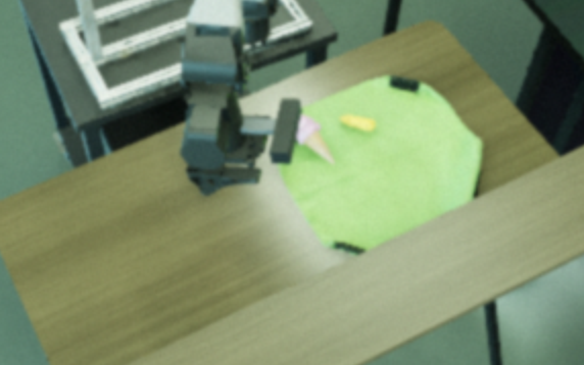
Question: Give me the depth of the spot at pixel (174, 213).
a: 274cm b: 562cm c: 133cm d: 1156cm
Answer: c

Question: Distance of the spot at pixel (413, 235) from the lens?
a: 530cm b: 118cm c: 56cm d: 250cm
Answer: b

Question: whether the spot at pixel (358, 353) is farther from the viewer than the spot at pixel (368, 223)
a: Yes b: No
Answer: b

Question: From this vantage point, how far off is the spot at pixel (442, 317)?
a: 112cm b: 65cm
Answer: a

Question: Range to the spot at pixel (123, 245)?
a: 257cm b: 509cm c: 130cm
Answer: c

Question: Need depth of the spot at pixel (76, 223) from the camera.
a: 238cm b: 73cm c: 132cm d: 40cm
Answer: c

Question: What's the as-the-crow-flies distance from the spot at pixel (174, 213) to the spot at pixel (368, 223)?
a: 28cm b: 13cm
Answer: a

Question: What's the length of the vector from the spot at pixel (442, 317) to the spot at pixel (123, 245)?
a: 46cm b: 23cm
Answer: a

